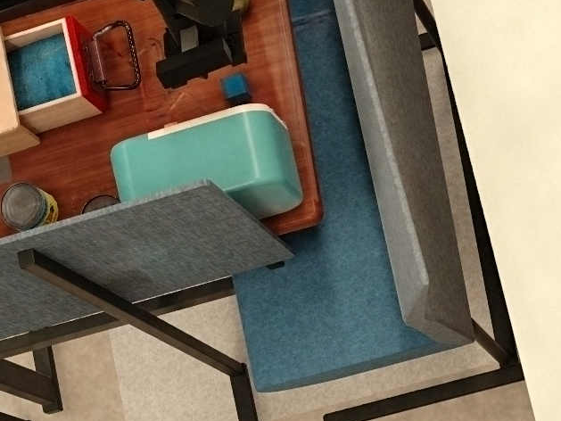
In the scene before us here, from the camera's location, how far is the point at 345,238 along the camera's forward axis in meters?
2.652

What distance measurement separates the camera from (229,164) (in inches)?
92.31

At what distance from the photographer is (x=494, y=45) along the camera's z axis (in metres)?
2.410

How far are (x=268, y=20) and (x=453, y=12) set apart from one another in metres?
0.267

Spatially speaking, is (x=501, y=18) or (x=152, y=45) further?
(x=152, y=45)

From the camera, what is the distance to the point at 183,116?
254.7 centimetres

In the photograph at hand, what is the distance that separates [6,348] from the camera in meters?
2.847

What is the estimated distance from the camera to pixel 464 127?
2395mm

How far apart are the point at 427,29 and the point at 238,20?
72.5 cm

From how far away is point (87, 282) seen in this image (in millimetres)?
2458

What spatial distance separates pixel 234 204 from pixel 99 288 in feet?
0.972

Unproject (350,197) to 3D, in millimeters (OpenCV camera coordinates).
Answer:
(99, -18, 2665)

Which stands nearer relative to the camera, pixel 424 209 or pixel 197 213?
pixel 197 213

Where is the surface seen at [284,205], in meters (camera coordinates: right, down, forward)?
(0.005, -0.006, 2.437)

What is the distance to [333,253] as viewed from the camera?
8.700 feet

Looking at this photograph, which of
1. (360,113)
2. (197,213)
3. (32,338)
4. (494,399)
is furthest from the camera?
(494,399)

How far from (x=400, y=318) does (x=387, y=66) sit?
1.154 ft
